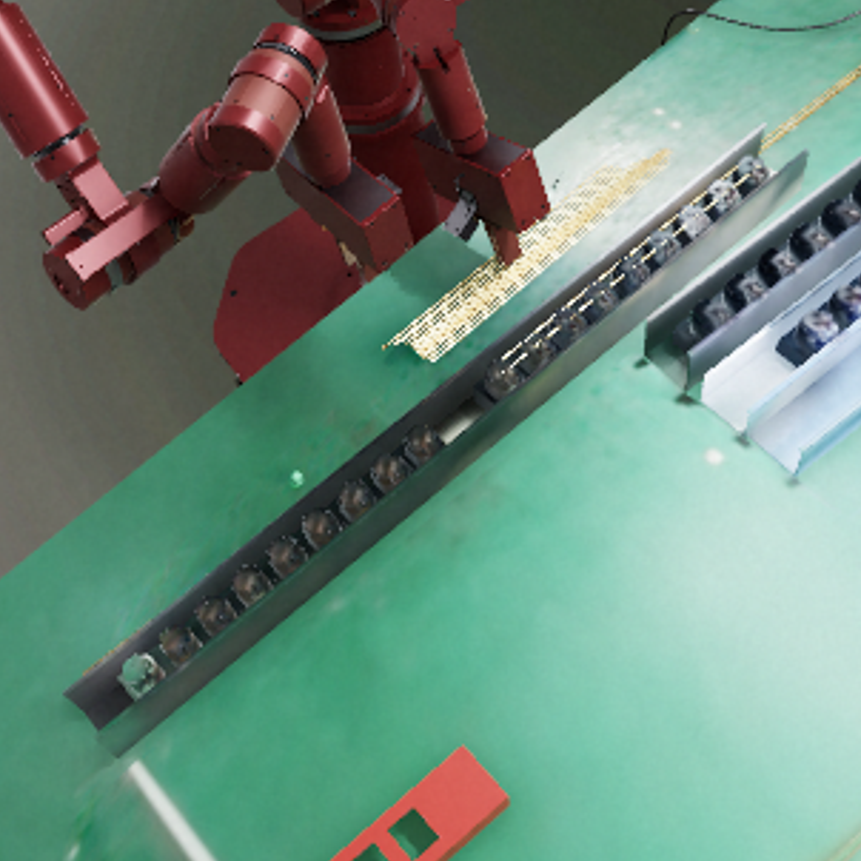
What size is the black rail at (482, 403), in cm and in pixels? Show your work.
Real span ≈ 86.3 cm
Opposite edges: (92, 723), (771, 168)
Span in the image = √((771 − 92)² + (723 − 168)²) = 877 px
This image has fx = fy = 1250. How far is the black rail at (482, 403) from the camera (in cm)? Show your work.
Depth = focal length × real span ÷ span in the image = 1250 × 86.3 ÷ 877 = 123.0 cm
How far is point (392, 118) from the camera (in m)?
1.500
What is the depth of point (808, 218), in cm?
125.9
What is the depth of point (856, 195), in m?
1.227
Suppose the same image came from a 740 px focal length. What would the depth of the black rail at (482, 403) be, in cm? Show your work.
Depth = focal length × real span ÷ span in the image = 740 × 86.3 ÷ 877 = 72.8 cm
